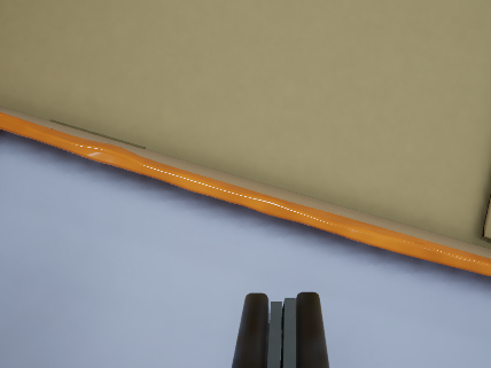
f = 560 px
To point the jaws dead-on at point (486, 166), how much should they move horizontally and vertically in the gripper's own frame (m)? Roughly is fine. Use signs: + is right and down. [+0.09, +0.04]
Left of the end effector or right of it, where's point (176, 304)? left
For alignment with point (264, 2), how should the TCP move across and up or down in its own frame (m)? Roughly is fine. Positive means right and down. [-0.01, -0.03]
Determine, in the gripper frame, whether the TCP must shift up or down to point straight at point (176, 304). down
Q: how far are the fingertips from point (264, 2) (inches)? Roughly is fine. 7
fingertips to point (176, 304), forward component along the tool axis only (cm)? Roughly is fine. 11
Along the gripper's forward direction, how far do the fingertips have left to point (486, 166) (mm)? 134
